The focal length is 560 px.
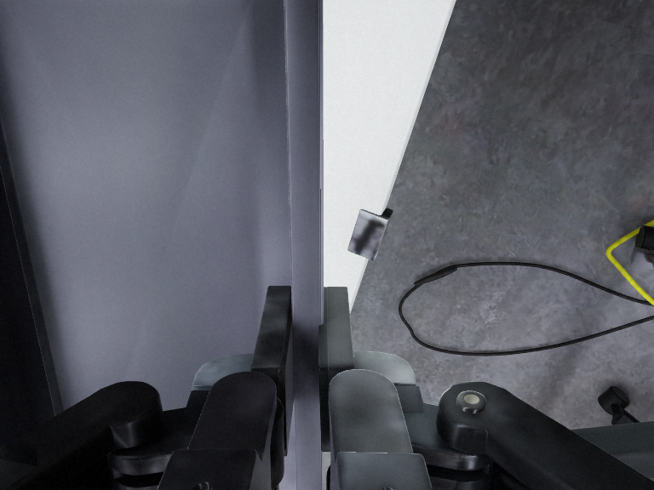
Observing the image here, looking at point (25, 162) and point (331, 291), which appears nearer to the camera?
point (331, 291)

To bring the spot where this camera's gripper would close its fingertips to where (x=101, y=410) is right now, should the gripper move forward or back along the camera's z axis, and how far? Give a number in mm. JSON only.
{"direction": "back", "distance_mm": 54}

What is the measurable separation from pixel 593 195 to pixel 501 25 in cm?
39.6

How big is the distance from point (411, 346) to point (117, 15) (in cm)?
136.2

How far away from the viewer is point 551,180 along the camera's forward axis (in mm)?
1189

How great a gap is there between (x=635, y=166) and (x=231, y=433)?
1.234 meters

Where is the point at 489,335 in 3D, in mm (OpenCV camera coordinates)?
(392, 219, 1362)

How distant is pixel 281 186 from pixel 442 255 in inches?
47.80

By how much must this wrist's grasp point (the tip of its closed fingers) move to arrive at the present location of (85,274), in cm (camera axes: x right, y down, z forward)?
(-7.0, -1.1, 2.7)

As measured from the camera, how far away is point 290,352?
0.122 metres

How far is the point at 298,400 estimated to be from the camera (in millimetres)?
133

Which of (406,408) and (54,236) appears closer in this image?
(406,408)

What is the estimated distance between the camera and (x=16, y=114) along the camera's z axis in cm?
15.9

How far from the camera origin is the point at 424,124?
1224 millimetres

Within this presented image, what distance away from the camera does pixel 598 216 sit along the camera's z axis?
46.75 inches

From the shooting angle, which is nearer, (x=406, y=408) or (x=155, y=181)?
(x=406, y=408)

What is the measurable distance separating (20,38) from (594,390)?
4.722 feet

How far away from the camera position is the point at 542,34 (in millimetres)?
1095

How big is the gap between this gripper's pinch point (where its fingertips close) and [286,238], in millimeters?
22

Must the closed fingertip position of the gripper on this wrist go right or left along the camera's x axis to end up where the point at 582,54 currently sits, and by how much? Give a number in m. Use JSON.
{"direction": "right", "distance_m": 0.496}

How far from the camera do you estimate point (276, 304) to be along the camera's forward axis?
0.131m

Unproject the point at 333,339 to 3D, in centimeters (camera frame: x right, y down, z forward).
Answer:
(0.1, 2.0, 11.8)

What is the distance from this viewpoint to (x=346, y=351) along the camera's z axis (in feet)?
0.373

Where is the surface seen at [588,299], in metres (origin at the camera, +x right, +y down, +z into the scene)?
(0.584, 0.123, 1.258)

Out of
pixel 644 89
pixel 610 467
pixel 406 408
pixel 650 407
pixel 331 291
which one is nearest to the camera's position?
pixel 610 467

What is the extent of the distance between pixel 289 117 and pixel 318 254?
29 millimetres

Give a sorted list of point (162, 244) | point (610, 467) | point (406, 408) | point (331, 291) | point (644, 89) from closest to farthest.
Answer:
point (610, 467) → point (406, 408) → point (331, 291) → point (162, 244) → point (644, 89)
